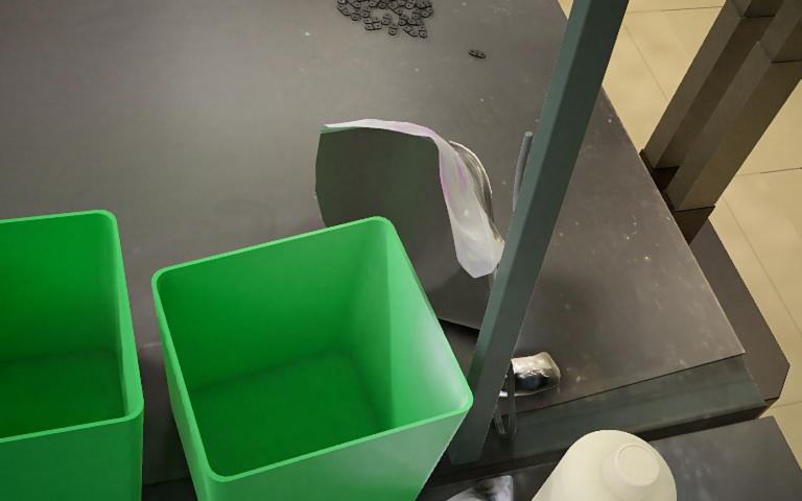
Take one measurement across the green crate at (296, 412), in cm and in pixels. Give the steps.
Physical span ≈ 22.4 cm
Edge pixels: (173, 412), (448, 345)
Span in the image = √((448 - 173)² + (412 - 345)²) = 283 px
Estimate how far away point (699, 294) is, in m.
1.105
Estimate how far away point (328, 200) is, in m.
0.932
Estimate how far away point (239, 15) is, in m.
1.243
